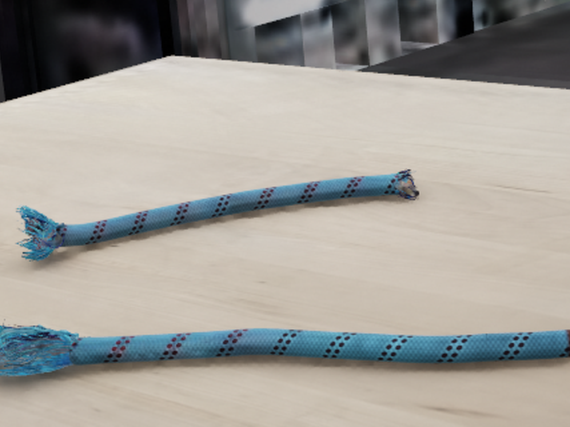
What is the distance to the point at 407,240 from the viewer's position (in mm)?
1016

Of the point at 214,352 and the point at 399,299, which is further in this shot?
the point at 399,299

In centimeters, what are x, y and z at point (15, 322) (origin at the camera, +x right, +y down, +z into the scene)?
(-13.7, 5.5, 94.1)

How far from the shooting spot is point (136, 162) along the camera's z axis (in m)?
1.249

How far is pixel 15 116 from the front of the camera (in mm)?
1429

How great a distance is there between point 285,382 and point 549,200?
0.298 meters

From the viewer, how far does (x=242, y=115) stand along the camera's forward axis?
1.360 meters

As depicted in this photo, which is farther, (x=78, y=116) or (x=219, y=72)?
(x=219, y=72)

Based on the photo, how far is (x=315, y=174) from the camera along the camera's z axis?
3.854 feet

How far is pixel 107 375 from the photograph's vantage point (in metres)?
0.853

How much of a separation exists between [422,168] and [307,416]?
0.404 m

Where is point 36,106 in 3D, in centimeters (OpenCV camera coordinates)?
(-19.6, -8.5, 146.1)

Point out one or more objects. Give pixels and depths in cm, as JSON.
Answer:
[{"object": "blue rope", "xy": [23, 344], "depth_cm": 85.2}]

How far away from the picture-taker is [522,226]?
1.023 meters

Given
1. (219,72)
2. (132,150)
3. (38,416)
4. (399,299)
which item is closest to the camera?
(38,416)

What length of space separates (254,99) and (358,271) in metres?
0.459

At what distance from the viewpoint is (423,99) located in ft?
4.448

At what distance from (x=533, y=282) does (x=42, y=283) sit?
10.44 inches
